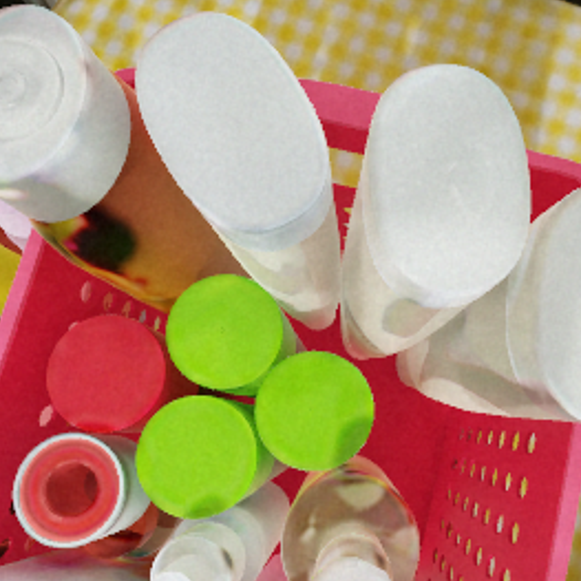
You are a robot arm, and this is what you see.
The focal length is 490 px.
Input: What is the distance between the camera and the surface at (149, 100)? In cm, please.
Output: 12.3
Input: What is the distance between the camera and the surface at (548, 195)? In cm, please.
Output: 16.8
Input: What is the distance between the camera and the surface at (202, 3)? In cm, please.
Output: 36.9
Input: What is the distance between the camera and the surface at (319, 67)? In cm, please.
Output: 34.6
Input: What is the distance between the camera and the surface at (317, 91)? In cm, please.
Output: 17.4
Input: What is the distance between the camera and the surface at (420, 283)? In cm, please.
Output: 10.6
